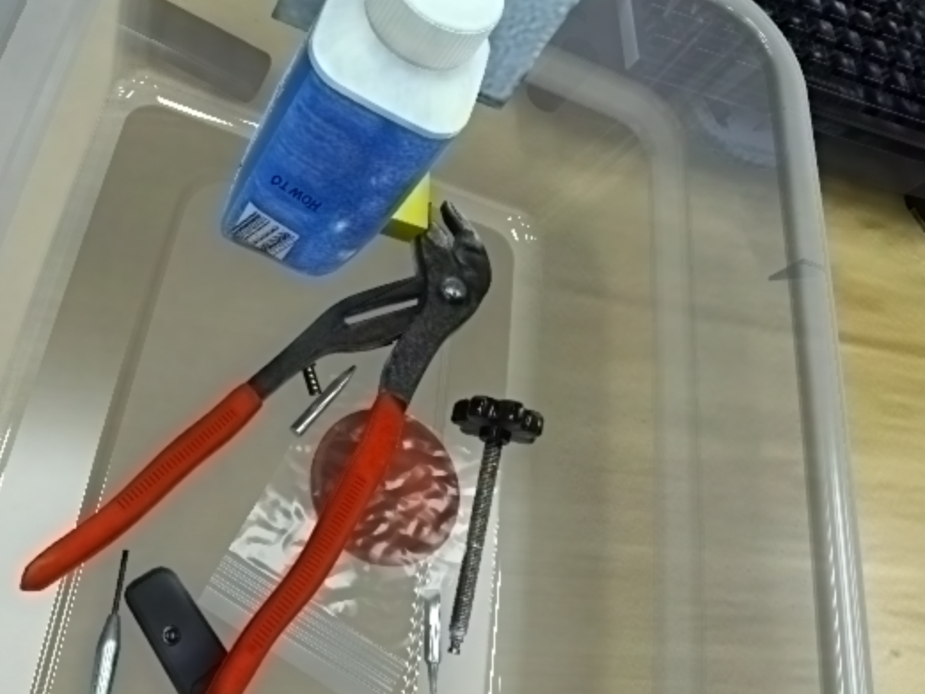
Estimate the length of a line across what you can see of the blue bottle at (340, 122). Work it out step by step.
True size ≈ 5.9 cm
Edge pixels: (277, 87), (429, 172)
Size in pixels = sqrt((429 - 277)^2 + (172 - 87)^2) = 174 px
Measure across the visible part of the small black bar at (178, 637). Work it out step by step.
True size ≈ 2.0 cm
Edge pixels: (154, 653), (207, 620)
Size in pixels = sqrt((207 - 154)^2 + (653 - 620)^2) = 62 px
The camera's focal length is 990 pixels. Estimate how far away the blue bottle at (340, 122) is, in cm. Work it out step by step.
Distance = focal length * true size / size in pixels = 990 * 5.9 / 174 = 33.6 cm
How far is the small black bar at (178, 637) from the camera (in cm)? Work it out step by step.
Distance = focal length * true size / size in pixels = 990 * 2.0 / 62 = 31.9 cm
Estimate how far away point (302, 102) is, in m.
0.323
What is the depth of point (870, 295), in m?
0.558
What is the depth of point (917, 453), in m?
0.520
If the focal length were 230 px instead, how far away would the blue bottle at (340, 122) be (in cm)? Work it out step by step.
Distance = focal length * true size / size in pixels = 230 * 5.9 / 174 = 7.8 cm
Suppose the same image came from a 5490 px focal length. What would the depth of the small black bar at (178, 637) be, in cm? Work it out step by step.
Distance = focal length * true size / size in pixels = 5490 * 2.0 / 62 = 177.1 cm
